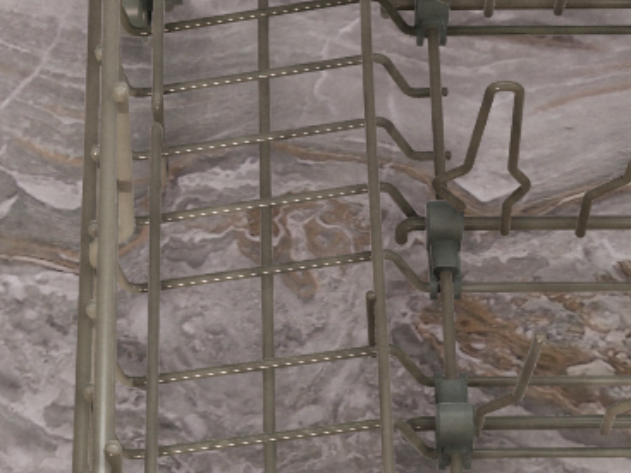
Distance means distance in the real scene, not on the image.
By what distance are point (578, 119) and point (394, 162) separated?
0.240ft

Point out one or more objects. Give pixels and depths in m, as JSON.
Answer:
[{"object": "metal wire dish rack", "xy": [110, 203], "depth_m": 0.772}]

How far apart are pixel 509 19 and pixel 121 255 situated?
0.186m

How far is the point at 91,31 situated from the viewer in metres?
0.907

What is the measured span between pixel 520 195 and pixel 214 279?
109mm

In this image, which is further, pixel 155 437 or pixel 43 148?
pixel 43 148

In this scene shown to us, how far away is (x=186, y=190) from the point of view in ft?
3.530

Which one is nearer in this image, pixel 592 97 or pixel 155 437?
pixel 155 437

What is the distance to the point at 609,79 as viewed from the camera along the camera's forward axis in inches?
43.72

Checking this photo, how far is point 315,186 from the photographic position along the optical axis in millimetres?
1078

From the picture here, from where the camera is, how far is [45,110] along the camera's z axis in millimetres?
1097

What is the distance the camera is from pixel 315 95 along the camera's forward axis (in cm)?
110.4

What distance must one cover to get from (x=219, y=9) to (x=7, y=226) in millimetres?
130

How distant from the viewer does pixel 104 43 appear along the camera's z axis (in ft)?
2.637

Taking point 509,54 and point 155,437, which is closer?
point 155,437

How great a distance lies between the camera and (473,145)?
3.189 ft

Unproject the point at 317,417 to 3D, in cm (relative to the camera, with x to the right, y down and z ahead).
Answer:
(0.1, 6.3, 101.8)

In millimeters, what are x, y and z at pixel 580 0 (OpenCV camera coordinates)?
(98, -87, 1074)
